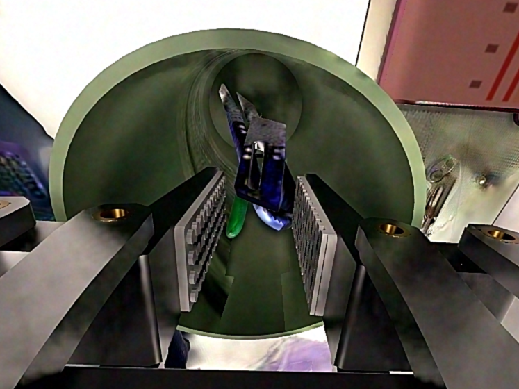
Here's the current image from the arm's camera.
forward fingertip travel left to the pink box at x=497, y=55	107 mm
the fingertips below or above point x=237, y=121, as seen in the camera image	Below
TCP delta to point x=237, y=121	16 mm left, then 27 mm up, then 77 mm forward
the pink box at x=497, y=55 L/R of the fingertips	Right
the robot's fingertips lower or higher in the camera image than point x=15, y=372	Higher
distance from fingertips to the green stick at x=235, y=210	29 mm
